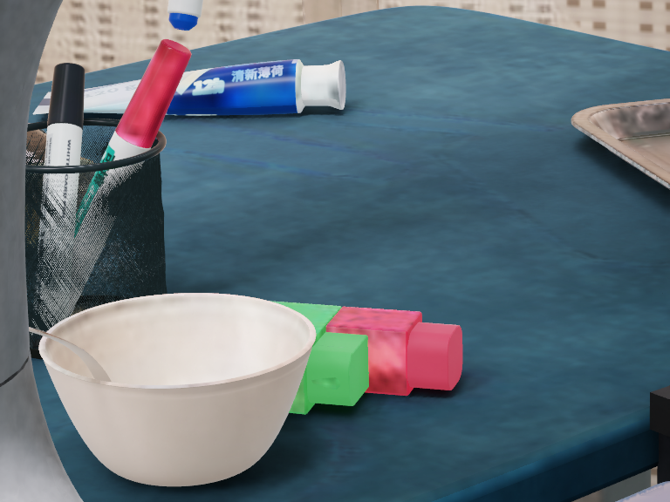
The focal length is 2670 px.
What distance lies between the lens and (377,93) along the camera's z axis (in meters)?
1.744

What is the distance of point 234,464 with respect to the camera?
111.0 cm

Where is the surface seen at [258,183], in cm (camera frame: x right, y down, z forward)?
(-4.4, -3.9, 155.1)

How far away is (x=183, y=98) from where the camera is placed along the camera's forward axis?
168.4cm

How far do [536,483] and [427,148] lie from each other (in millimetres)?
500

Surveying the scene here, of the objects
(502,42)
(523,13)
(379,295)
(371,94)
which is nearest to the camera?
(379,295)

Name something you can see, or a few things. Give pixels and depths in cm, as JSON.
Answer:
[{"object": "white bowl", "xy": [217, 418], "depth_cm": 108.6}, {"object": "blue white toothpaste tube", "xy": [204, 90], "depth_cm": 168.4}, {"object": "black pen holder", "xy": [139, 215], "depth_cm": 126.3}, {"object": "red toy block", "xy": [423, 348], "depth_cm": 120.2}]

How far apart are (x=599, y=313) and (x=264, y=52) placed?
600mm

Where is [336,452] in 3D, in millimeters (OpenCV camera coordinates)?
(1, 87, 1150)

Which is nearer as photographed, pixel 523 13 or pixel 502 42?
pixel 502 42

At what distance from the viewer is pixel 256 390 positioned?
1.088m

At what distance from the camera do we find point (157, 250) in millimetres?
1281

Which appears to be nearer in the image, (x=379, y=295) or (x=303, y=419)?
(x=303, y=419)

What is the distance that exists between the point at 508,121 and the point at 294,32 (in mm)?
296

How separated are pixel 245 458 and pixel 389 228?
0.366 metres

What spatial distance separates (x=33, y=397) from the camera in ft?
2.730

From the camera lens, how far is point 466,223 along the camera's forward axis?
146.5 cm

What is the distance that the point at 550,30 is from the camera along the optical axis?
6.244 feet
